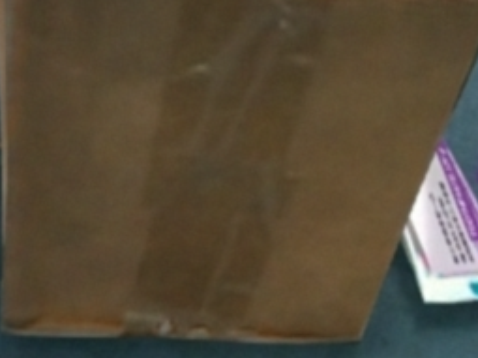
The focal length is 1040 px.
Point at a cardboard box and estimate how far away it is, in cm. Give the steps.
Location: (179, 184)
Opposite edges: (0, 115), (451, 115)
Span in pixels = 451 - 0 = 451 px
True span ~ 13.0 cm
Depth = focal length * true span / span in pixels = 1040 * 13.0 / 451 = 30.0 cm
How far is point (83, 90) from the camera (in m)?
0.281
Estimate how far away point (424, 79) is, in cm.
29.7
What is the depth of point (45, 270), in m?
0.335
